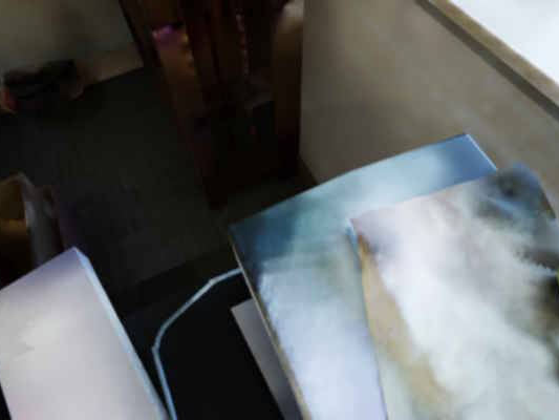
> Is the spot at pixel (451, 133) nearer to the point the photo was taken from than the pale cable at (156, 340)?
nope
> For my depth test, please say which of the spot at pixel (511, 357) and the white box at (88, 362) is the farther object. Use a full sentence.
Depth comparison of the spot at pixel (511, 357) and the white box at (88, 362): the farther is the white box at (88, 362).
> Need to know if the spot at pixel (20, 106) is further from the camera than the spot at pixel (292, 106).
yep
> Would you say the spot at pixel (270, 323) is behind the spot at pixel (424, 40), depth-wise, from the camera's view?
nope
> Depth reading at the spot at pixel (444, 402)? Use a full sentence.
The spot at pixel (444, 402) has a depth from the camera of 22.0 cm.
